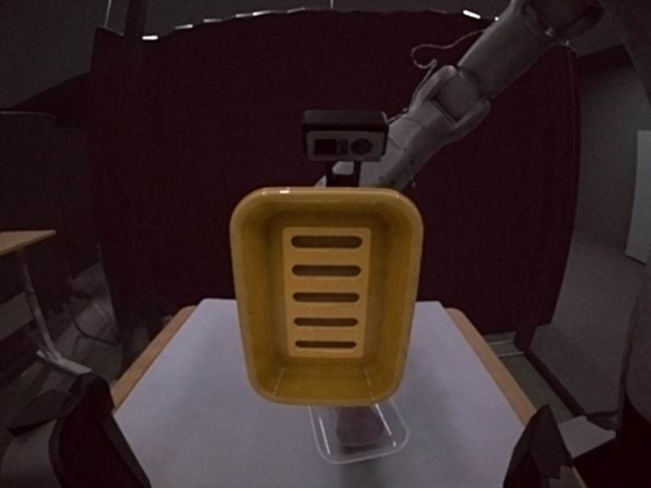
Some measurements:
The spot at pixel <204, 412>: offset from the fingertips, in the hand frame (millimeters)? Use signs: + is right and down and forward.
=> (-146, 201, 167)
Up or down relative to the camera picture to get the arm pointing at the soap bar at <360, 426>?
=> down
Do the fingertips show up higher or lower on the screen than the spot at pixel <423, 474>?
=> higher
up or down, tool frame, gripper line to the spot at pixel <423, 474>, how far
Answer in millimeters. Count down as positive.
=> 201
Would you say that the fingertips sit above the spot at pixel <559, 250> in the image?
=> no
